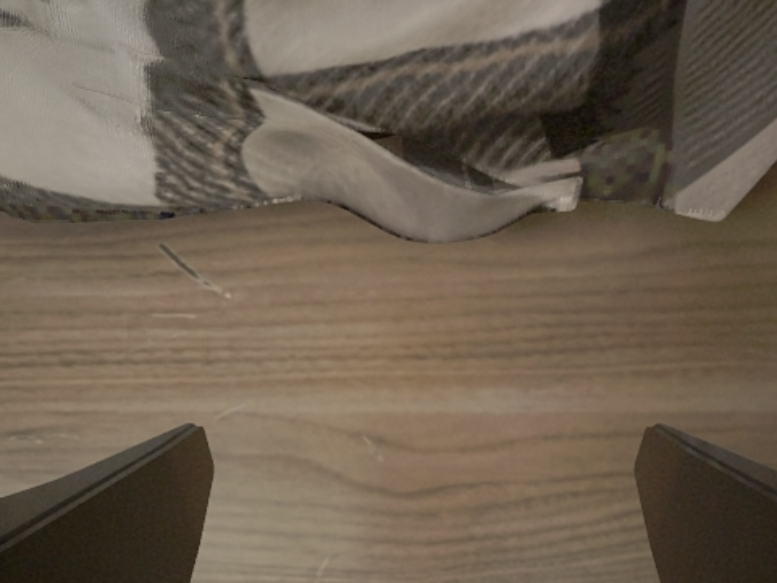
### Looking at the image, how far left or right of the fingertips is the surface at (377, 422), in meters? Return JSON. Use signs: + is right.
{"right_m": -0.017}

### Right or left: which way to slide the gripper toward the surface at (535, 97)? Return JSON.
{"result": "right"}

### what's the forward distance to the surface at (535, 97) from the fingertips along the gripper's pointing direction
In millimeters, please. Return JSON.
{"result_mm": 194}

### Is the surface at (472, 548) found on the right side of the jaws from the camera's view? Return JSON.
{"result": true}

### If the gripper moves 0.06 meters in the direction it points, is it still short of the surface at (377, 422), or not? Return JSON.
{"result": true}

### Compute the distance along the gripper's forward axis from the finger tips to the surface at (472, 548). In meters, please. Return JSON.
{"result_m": 0.105}

